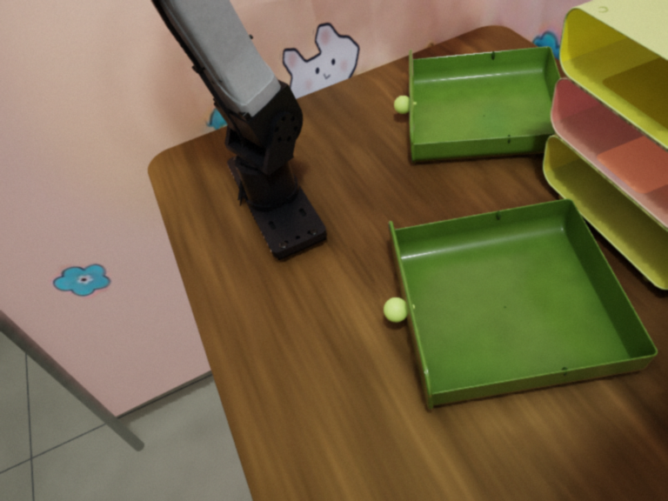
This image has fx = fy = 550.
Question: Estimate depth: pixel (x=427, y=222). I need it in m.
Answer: 0.656 m.

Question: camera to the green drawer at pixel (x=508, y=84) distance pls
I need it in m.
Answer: 0.802 m.

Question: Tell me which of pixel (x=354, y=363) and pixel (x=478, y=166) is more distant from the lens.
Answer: Pixel (x=478, y=166).

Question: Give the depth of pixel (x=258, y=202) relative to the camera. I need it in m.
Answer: 0.674 m.

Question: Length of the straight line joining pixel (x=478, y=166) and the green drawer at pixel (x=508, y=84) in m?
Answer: 0.180 m.

